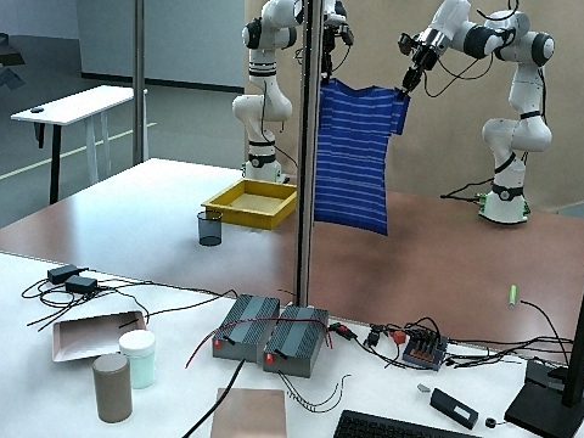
Length of the brown cylinder at [118, 387] (longest side)?
Judging from the image, the brown cylinder at [118, 387] is about 0.5 feet long.
The brown cylinder at [118, 387] or the tub at [245, 196], farther from camera?
Comparing how far the brown cylinder at [118, 387] and the tub at [245, 196] are from the camera, the farther is the tub.
Tell me if the brown cylinder at [118, 387] would slide into a 0.3 feet opening without touching the sides. (Y/N)
Y
